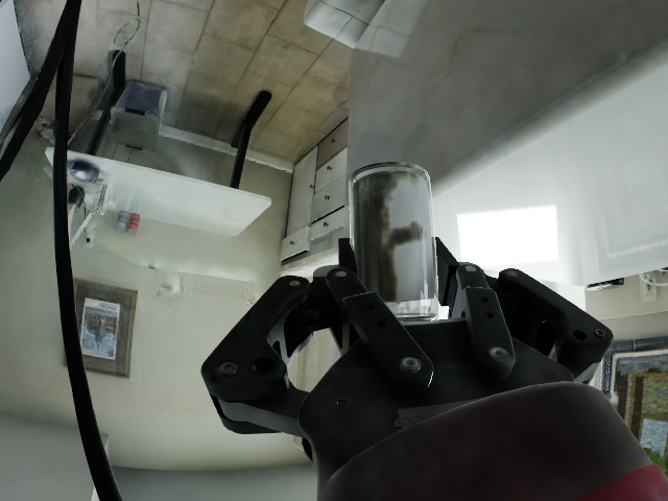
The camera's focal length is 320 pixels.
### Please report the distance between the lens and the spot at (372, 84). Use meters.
roughly 0.311 meters

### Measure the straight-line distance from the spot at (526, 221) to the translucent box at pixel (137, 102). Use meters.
roughly 2.014 meters

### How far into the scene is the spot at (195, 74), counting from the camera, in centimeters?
roughly 154.0 centimeters

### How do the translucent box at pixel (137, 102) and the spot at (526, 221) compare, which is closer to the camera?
the spot at (526, 221)

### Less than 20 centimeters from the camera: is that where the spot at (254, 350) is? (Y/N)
Y

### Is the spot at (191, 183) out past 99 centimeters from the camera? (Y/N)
Y

